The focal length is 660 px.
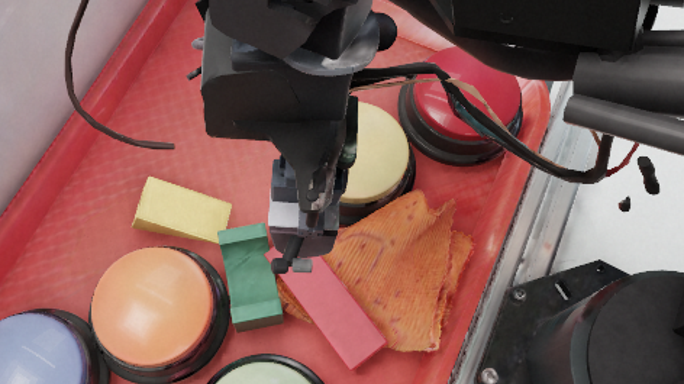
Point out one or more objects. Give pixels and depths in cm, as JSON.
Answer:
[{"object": "orange button", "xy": [154, 331], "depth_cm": 37.3}, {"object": "orange cloth", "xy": [390, 245], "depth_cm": 42.0}, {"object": "red block", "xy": [342, 336], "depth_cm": 40.1}, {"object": "green arch block", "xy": [245, 296], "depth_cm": 41.1}]

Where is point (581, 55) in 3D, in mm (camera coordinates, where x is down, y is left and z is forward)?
(-26, -46, 133)

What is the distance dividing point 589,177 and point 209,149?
0.291m

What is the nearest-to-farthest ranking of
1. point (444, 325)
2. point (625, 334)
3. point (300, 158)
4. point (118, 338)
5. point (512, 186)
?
point (300, 158)
point (625, 334)
point (118, 338)
point (444, 325)
point (512, 186)

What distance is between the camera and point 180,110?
475 millimetres

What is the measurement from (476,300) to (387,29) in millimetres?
211

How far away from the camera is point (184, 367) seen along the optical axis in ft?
1.278

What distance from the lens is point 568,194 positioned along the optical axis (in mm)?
445

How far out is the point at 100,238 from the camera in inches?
17.05

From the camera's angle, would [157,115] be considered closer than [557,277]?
No

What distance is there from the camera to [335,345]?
400 mm

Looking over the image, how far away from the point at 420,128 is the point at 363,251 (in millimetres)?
97

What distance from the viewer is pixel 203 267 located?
403 mm

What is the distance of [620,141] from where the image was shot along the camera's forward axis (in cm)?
49.7

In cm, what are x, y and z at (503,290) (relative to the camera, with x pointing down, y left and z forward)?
(6.1, -9.9, 41.6)

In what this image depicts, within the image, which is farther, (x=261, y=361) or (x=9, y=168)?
(x=9, y=168)

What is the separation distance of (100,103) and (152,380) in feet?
0.648

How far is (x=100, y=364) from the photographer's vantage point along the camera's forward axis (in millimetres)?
389
